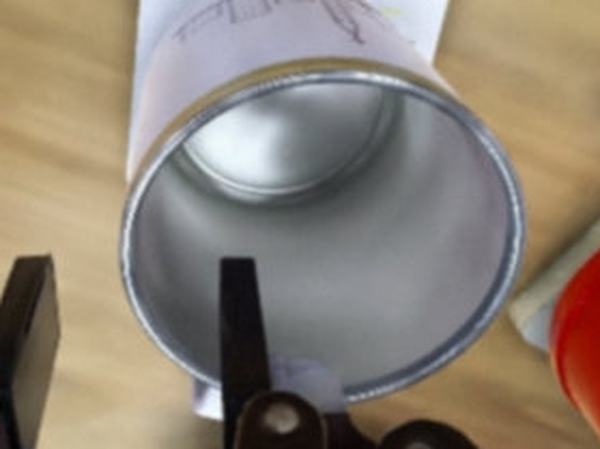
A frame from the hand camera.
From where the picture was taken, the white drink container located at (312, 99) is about 0.231 m away.
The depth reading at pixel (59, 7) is 0.220 m.
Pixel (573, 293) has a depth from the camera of 0.289 m.
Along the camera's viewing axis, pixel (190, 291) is 0.190 m out.
